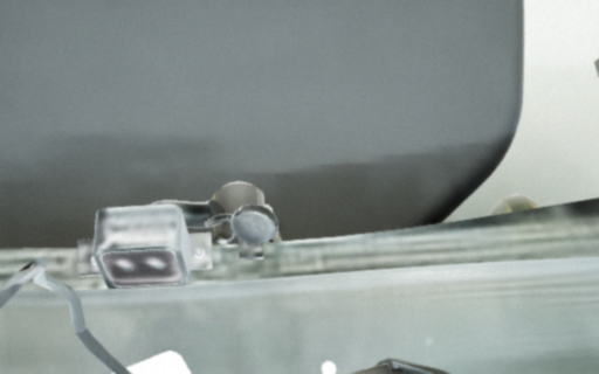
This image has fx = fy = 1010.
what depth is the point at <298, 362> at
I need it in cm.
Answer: 58.3 centimeters
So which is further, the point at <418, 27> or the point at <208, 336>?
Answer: the point at <418, 27>
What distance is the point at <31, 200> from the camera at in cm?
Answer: 84.6 centimeters
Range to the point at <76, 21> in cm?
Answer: 90.6 centimeters
